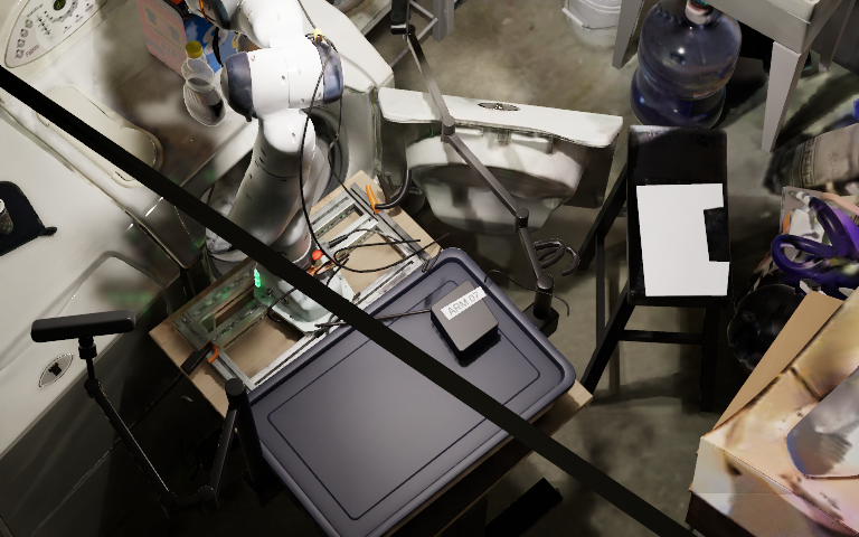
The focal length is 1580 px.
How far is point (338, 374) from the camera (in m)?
3.124
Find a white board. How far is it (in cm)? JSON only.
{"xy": [682, 271], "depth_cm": 355.3}
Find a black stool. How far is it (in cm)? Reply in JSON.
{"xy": [670, 161], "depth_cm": 369.8}
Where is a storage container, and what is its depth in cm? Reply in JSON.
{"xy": [442, 463], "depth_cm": 304.0}
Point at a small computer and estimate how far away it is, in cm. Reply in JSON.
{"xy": [459, 312], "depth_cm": 313.1}
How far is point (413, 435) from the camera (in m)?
3.065
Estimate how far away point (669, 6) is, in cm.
424.2
